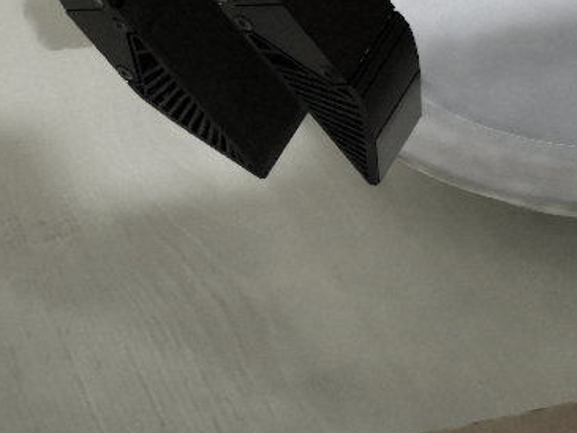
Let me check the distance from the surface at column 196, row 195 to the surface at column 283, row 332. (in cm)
9
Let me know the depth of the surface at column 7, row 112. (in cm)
87
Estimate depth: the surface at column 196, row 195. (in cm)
82
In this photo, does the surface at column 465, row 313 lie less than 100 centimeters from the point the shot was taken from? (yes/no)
yes
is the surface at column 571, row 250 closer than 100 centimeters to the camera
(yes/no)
yes
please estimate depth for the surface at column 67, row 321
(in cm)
75
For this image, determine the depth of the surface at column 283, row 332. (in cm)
75
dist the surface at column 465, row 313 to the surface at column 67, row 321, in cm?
14
